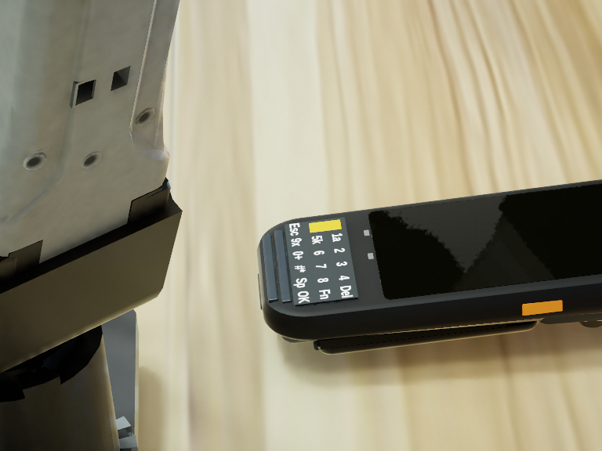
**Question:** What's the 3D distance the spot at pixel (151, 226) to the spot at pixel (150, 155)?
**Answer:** 1.1 inches

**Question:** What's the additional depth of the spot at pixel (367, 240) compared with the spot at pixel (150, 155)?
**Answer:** 8.9 inches

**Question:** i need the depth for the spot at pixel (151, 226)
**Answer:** 19.4 inches

